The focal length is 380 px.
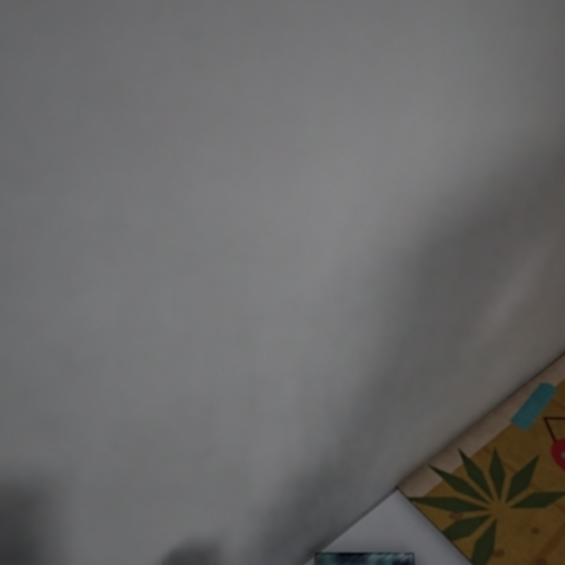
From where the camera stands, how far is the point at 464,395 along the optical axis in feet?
0.60

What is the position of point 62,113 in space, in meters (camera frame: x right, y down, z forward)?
(-0.028, -0.021, 0.067)

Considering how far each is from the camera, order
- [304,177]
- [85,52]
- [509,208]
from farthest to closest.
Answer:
[509,208] → [304,177] → [85,52]

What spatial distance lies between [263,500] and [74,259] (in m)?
0.10

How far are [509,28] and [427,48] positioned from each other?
0.099 ft

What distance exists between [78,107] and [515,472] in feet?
0.74

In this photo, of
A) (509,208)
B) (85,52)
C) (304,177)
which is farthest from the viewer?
(509,208)

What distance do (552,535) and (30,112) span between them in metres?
0.23

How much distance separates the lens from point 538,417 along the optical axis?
20.2 centimetres

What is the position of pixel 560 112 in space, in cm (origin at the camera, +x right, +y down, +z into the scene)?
(9.6, -5.7, 12.8)

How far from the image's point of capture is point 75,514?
89 millimetres

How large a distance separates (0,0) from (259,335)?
0.06 m

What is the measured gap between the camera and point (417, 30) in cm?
8.9

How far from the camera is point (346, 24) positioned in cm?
8.2

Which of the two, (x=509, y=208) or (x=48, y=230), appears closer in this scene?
(x=48, y=230)

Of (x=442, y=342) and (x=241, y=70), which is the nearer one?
(x=241, y=70)

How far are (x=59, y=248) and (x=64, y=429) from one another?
1.42 inches

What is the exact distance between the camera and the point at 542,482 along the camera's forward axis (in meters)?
0.16

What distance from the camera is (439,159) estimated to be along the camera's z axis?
0.11 meters

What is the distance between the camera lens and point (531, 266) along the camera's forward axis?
163 mm

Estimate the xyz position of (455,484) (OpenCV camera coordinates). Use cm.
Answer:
(9.2, 10.8, 17.3)

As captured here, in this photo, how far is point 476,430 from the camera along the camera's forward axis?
20.1 centimetres
